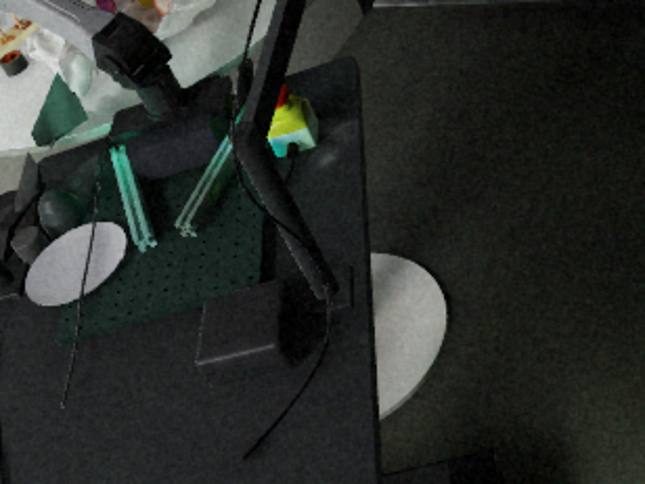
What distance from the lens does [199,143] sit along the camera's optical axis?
63.36 inches

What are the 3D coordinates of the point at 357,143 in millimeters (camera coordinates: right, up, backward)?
(50, 141, -1551)

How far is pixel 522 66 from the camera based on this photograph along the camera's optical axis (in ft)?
10.771

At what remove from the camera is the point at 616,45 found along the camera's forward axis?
317.9 centimetres

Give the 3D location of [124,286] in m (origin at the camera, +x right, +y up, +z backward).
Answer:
(-0.274, -0.062, -1.495)

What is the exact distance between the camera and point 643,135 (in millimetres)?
2847

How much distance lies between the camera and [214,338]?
1.285 m

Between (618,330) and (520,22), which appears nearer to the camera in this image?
(618,330)

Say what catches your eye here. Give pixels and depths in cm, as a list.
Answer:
- white saucer (65,265): 158.2 cm
- wooden peg toy (24,32): 205.9 cm

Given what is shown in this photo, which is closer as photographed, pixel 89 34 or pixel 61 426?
pixel 61 426

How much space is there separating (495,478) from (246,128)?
1151 millimetres

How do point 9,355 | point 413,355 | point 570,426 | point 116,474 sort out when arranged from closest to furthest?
point 116,474 → point 9,355 → point 570,426 → point 413,355

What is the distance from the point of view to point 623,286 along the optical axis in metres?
2.495

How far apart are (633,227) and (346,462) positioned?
1676 millimetres

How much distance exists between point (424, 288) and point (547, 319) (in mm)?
351

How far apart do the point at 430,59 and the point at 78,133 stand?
1970 mm

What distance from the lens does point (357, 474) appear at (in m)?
1.122

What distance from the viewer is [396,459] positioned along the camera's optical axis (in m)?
2.378
